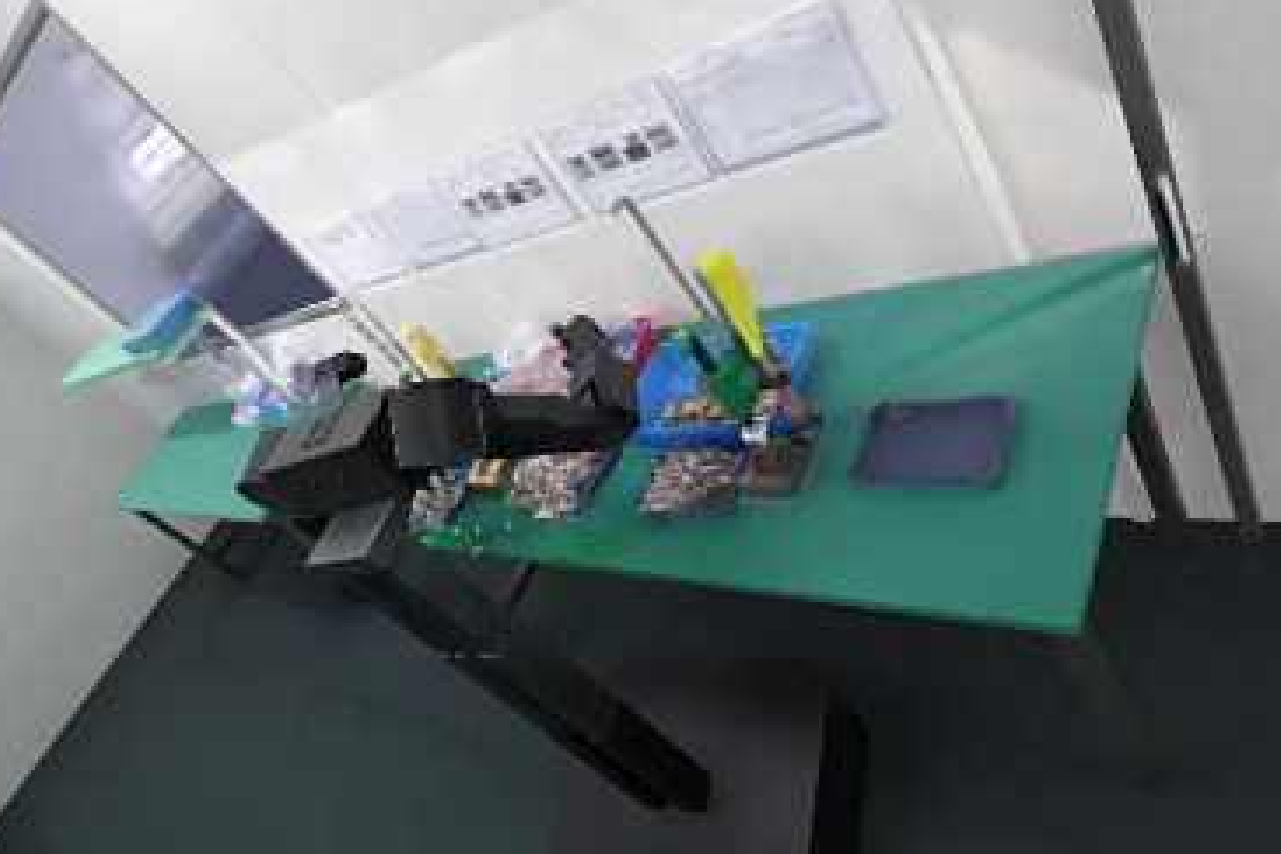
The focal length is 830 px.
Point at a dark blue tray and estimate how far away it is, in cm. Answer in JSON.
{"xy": [911, 428], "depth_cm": 129.4}
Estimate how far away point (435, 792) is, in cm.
252.4
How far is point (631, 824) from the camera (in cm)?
175.9
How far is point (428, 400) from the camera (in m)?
1.07
